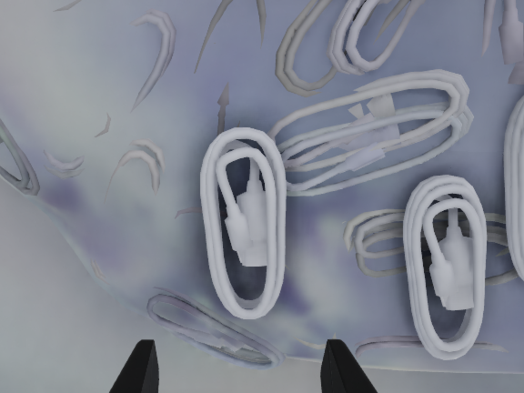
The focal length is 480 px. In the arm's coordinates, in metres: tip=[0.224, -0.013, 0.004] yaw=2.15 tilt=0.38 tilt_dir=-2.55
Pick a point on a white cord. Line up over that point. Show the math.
White cord: pixel (256, 244)
Where the gripper would land: (236, 240)
Gap right in the picture ≈ 0.007 m
Gap up in the picture ≈ -0.002 m
Picture right, in the arm's axes = (cos(yaw), sin(yaw)) = (cos(2.15), sin(2.15)) = (-0.547, 0.837)
Picture up, in the arm's axes = (-sin(yaw), cos(yaw)) = (-0.837, -0.547)
Move = gap right × picture right + gap up × picture up = 0.007 × (-0.547, 0.837) + (-0.002) × (-0.837, -0.547) = (-0.002, 0.007) m
Goal = tip + move = (0.224, -0.013) + (-0.002, 0.007) = (0.222, -0.006) m
Distance to move = √((-0.002)² + 0.007²) = 0.007 m
Lined up before the move (within 0.02 m)? 0.007 < 0.02, so yes
